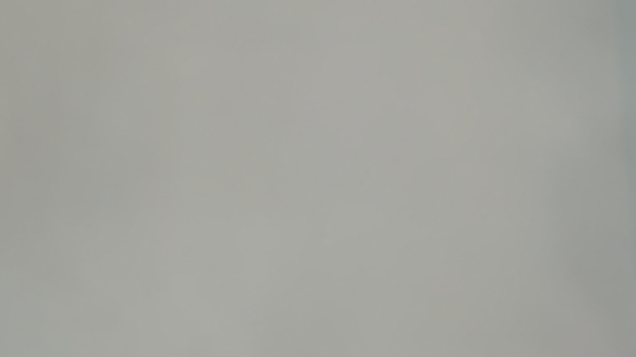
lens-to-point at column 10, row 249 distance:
13.0 centimeters.
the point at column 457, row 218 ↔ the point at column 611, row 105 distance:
1.6 centimeters.
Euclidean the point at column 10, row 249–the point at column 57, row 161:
0.8 centimeters.
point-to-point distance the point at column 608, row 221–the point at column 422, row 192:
1.4 centimeters.
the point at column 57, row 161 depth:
13.3 centimeters.
